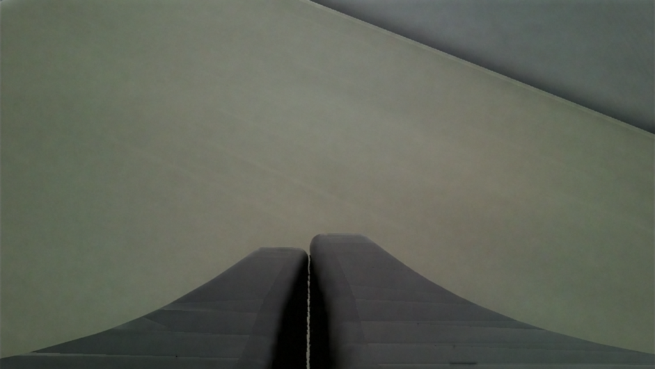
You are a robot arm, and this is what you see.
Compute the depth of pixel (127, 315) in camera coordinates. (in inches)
6.0 inches
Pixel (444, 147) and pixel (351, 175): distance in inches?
1.4 inches
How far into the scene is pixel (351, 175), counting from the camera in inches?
7.9 inches
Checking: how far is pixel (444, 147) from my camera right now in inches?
8.7 inches
